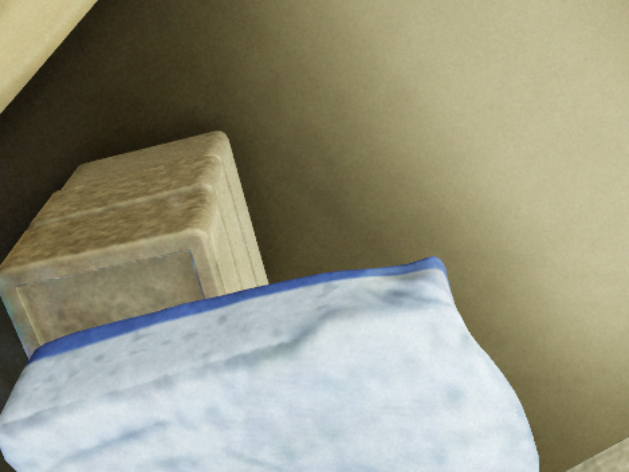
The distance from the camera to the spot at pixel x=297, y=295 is 4.0 inches.
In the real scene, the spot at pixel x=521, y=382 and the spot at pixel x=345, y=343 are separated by 8.8 inches, point to point.
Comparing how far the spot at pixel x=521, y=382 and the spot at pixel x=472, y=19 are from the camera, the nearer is the spot at pixel x=472, y=19.
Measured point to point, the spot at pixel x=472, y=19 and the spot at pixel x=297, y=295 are 6.5 inches apart.
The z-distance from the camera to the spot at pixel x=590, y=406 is 11.9 inches.
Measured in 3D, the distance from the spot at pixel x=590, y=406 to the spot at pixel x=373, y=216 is 4.8 inches.
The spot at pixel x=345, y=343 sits 3.6 inches from the camera.
